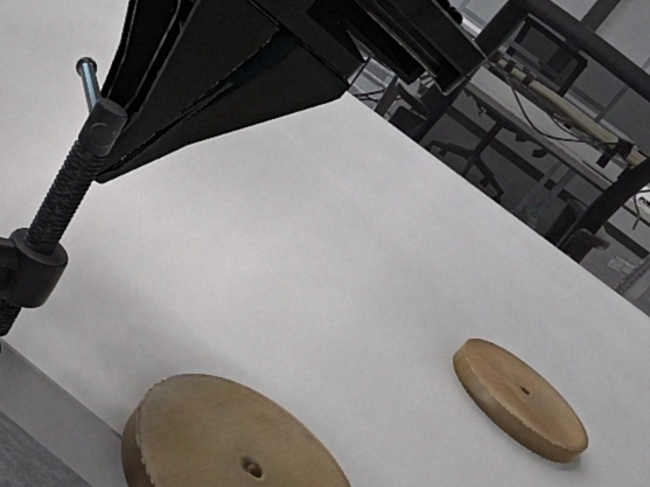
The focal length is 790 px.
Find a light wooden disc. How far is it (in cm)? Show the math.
Location: (505, 385)
Edge pixels: (463, 344), (576, 457)
Size in the image = √((576 − 463)² + (457 − 344)²) = 160 px
Physical size ≈ 8.8 cm
Depth = focal length × physical size / size in the image = 790 × 8.8 / 160 = 43.5 cm
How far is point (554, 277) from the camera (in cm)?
80.6
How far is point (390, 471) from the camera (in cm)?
34.1
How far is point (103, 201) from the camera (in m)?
0.385
